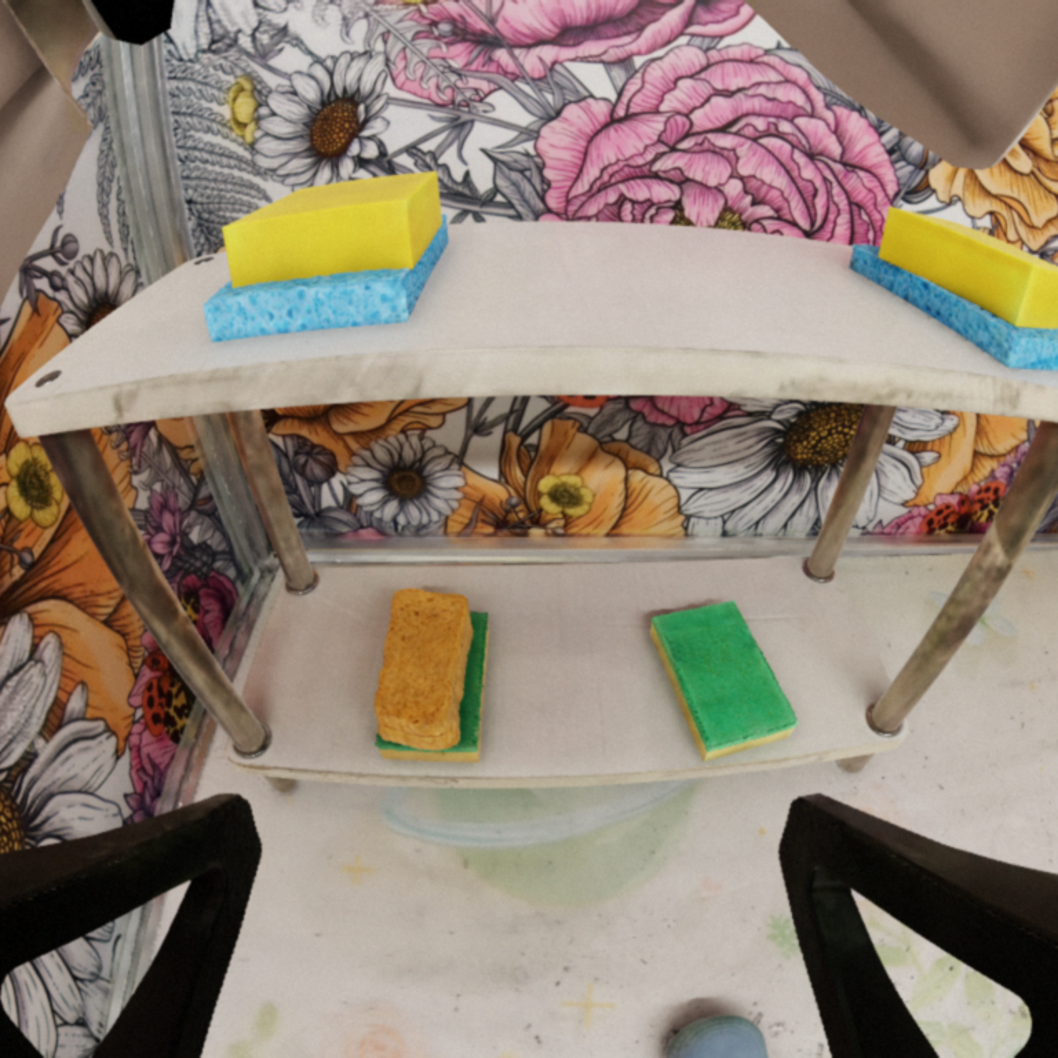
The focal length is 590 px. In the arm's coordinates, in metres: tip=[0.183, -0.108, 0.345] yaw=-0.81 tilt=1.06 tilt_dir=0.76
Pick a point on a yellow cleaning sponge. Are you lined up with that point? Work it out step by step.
Yellow cleaning sponge: pixel (914, 248)
Going straight down, the gripper lands at: (538, 994)
Gap right in the picture ~ 0.179 m
Gap up in the picture ~ 0.219 m
Picture right, in the arm's axes = (cos(yaw), sin(yaw)) = (cos(-0.81), sin(-0.81)) = (0.689, -0.724)
Picture up, in the arm's axes = (-sin(yaw), cos(yaw)) = (0.724, 0.689)
Move = gap right * picture right + gap up * picture up = 0.179 * (0.689, -0.724) + 0.219 * (0.724, 0.689) = (0.282, 0.021) m
New position = tip + move = (0.183, -0.108) + (0.282, 0.021) = (0.465, -0.087) m
Length of the move = sqrt(0.282**2 + 0.021**2) = 0.283 m
Lined up (within 0.02 m)? 0.283 >= 0.02, so no
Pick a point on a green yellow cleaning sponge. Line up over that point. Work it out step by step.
Green yellow cleaning sponge: pixel (703, 668)
Going straight down, the gripper lands at: (538, 994)
Gap right in the picture ~ 0.115 m
Gap up in the picture ~ 0.203 m
Picture right, in the arm's axes = (cos(yaw), sin(yaw)) = (cos(-0.81), sin(-0.81)) = (0.689, -0.724)
Picture up, in the arm's axes = (-sin(yaw), cos(yaw)) = (0.724, 0.689)
Move = gap right * picture right + gap up * picture up = 0.115 * (0.689, -0.724) + 0.203 * (0.724, 0.689) = (0.226, 0.057) m
New position = tip + move = (0.183, -0.108) + (0.226, 0.057) = (0.409, -0.051) m
Length of the move = sqrt(0.226**2 + 0.057**2) = 0.233 m
Lined up before moving (within 0.02 m)? 0.233 >= 0.02, so no
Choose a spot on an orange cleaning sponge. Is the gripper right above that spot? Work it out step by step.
Orange cleaning sponge: pixel (434, 637)
Going straight down, the gripper lands at: (538, 994)
Gap right in the picture ~ -0.067 m
Gap up in the picture ~ 0.209 m
Picture right, in the arm's axes = (cos(yaw), sin(yaw)) = (cos(-0.81), sin(-0.81)) = (0.689, -0.724)
Picture up, in the arm's axes = (-sin(yaw), cos(yaw)) = (0.724, 0.689)
Move = gap right * picture right + gap up * picture up = -0.067 * (0.689, -0.724) + 0.209 * (0.724, 0.689) = (0.105, 0.193) m
New position = tip + move = (0.183, -0.108) + (0.105, 0.193) = (0.288, 0.085) m
Length of the move = sqrt(0.105**2 + 0.193**2) = 0.220 m
Lined up (within 0.02 m)? 0.220 >= 0.02, so no
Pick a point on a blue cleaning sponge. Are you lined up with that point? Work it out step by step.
Blue cleaning sponge: pixel (360, 295)
Going straight down, the gripper lands at: (538, 994)
Gap right in the picture ~ -0.057 m
Gap up in the picture ~ 0.156 m
Picture right, in the arm's axes = (cos(yaw), sin(yaw)) = (cos(-0.81), sin(-0.81)) = (0.689, -0.724)
Picture up, in the arm's axes = (-sin(yaw), cos(yaw)) = (0.724, 0.689)
Move = gap right * picture right + gap up * picture up = -0.057 * (0.689, -0.724) + 0.156 * (0.724, 0.689) = (0.074, 0.149) m
New position = tip + move = (0.183, -0.108) + (0.074, 0.149) = (0.257, 0.041) m
Length of the move = sqrt(0.074**2 + 0.149**2) = 0.166 m
Lined up (within 0.02 m)? 0.166 >= 0.02, so no
